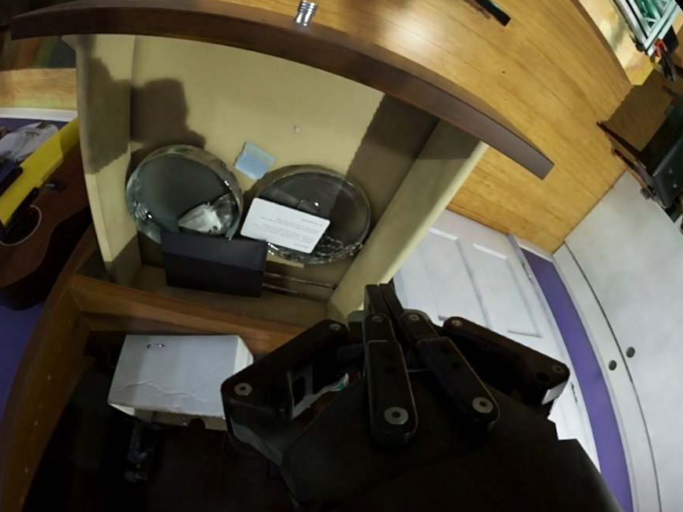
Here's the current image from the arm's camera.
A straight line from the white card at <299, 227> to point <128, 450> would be 17.2 in long.
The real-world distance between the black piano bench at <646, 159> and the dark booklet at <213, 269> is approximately 66.4 in.
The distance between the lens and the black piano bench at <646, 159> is 33.7 in.
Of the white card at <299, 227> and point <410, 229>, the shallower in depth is point <410, 229>.
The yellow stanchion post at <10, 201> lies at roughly 10.0 in from the camera.
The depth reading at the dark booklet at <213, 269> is 13.5 in.
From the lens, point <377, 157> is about 11.3 in away.
